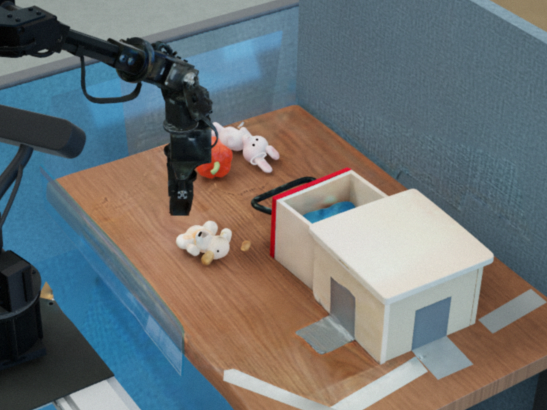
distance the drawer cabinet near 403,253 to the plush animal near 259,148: 0.37 meters.
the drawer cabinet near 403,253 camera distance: 1.35 meters.
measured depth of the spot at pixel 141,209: 1.59 meters.
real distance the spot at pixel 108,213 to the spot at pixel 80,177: 0.09 meters.
